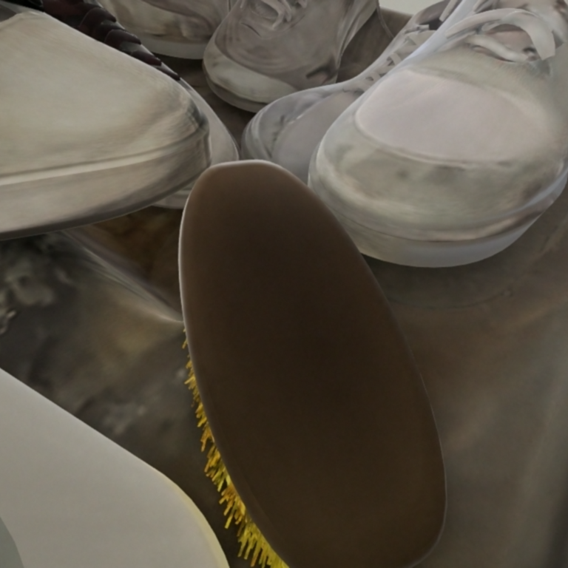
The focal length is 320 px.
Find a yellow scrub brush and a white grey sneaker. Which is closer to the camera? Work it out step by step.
Yellow scrub brush: at (355, 464), depth ≈ 5.6 cm
White grey sneaker: at (492, 90), depth ≈ 11.4 cm
Comparison: 5.6 < 11.4
Closer to the camera: yellow scrub brush
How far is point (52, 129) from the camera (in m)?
0.106
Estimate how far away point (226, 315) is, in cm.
7.2
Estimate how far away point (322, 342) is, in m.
0.070
